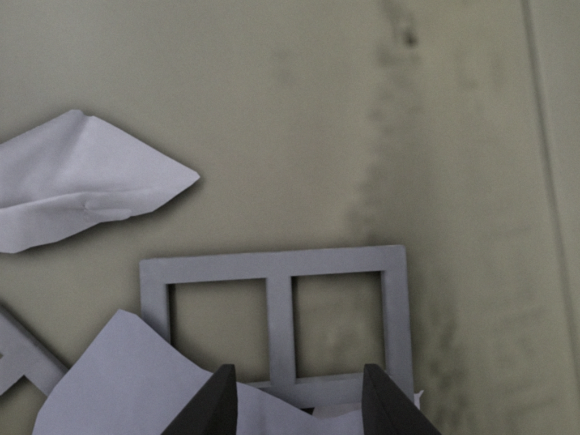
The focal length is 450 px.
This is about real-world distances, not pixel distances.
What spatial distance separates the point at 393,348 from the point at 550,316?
0.07 m

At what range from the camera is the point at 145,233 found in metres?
0.14

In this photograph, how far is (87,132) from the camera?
133 mm

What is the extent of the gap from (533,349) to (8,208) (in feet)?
0.61

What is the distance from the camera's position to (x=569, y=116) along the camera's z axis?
7.04 inches

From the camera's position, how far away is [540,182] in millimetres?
176

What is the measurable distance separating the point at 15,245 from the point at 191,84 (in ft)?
0.23

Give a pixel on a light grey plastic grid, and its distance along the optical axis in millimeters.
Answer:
(328,394), 145 millimeters

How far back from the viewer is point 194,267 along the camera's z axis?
141 mm

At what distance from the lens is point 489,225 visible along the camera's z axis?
0.17 m

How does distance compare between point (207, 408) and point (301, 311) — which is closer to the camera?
point (207, 408)

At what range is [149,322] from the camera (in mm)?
138

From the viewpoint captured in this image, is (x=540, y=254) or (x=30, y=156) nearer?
(x=30, y=156)

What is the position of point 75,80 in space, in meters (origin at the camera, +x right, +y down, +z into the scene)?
(-0.067, -0.043, 0.140)

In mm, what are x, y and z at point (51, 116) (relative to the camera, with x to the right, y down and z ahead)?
(-73, -31, 139)

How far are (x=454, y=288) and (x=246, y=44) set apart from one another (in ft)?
0.38

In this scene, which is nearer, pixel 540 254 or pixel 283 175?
pixel 283 175

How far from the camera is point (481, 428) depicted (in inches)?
6.70
